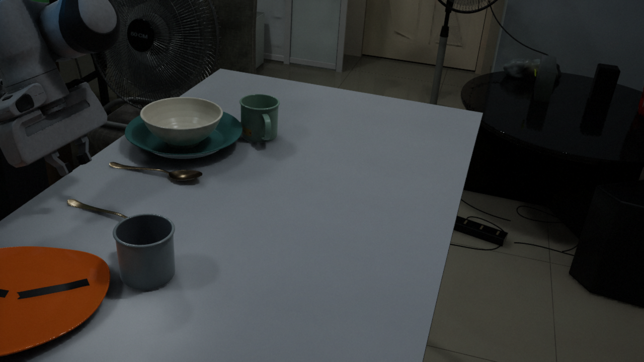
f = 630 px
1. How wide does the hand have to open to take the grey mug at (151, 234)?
About 8 centimeters.
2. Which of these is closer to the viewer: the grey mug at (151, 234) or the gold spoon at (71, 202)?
The grey mug.
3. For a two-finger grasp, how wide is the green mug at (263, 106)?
About 8 centimeters.
